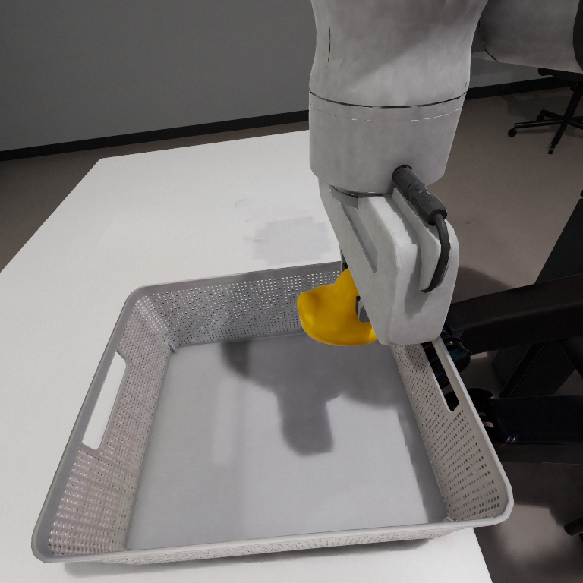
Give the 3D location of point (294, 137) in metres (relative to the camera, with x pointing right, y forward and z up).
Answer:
(0.011, 1.056, 0.485)

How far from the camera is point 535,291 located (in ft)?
2.450

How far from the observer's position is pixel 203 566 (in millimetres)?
318

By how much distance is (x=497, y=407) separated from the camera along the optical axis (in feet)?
1.938

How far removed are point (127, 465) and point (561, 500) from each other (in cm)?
116.1

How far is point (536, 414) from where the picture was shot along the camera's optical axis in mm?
571

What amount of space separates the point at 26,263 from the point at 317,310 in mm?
734

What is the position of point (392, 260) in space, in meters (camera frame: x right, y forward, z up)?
(0.051, 0.169, 0.015)

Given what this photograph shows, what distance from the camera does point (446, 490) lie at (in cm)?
32.3

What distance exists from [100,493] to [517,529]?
1080 millimetres

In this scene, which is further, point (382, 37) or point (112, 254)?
point (112, 254)

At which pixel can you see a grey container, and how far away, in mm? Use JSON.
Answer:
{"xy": [219, 467], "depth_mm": 376}

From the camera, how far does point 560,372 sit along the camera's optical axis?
1035 millimetres

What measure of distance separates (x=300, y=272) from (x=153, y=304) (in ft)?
0.660

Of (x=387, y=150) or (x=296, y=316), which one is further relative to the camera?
(x=296, y=316)

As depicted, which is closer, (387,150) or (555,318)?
(387,150)

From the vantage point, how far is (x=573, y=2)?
0.145 m

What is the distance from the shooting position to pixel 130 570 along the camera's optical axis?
322mm
